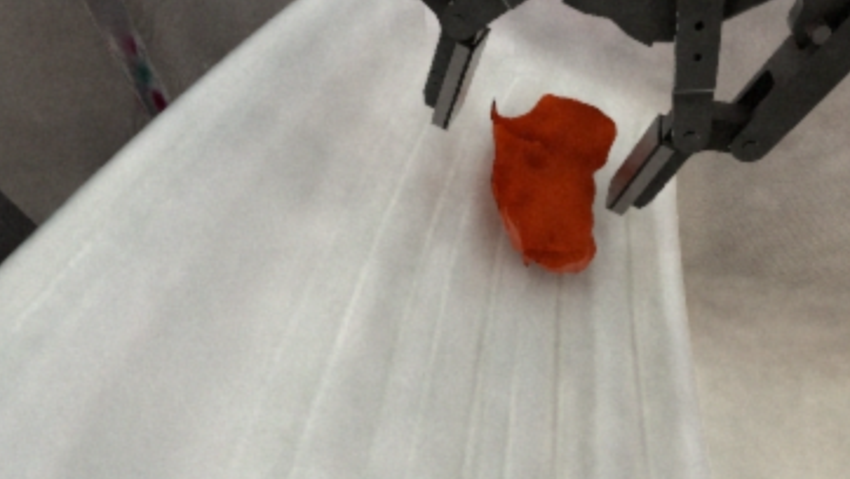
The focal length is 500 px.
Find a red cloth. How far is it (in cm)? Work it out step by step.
Location: (560, 149)
Edges: (490, 184), (596, 184)
Apparent span = 596 - 490 = 106 px
Physical span: about 4.5 cm
Distance from the camera = focal length * physical span / apparent span = 500 * 4.5 / 106 = 21.2 cm
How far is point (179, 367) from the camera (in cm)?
12.2
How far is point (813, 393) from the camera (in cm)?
38.3
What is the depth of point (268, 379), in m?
0.137
